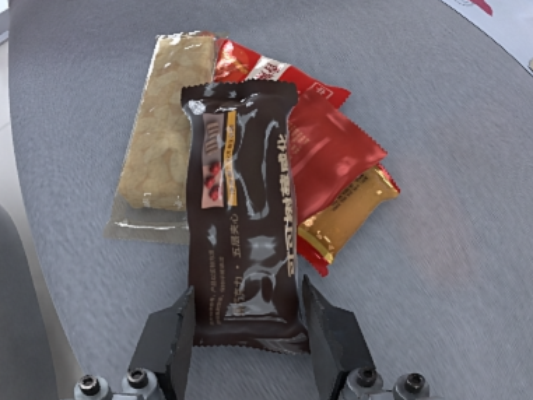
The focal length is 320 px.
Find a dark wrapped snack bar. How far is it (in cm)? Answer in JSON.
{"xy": [260, 217], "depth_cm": 12.2}
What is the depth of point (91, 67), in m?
0.218
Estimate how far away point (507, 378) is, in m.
0.118
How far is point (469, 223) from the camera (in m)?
0.158
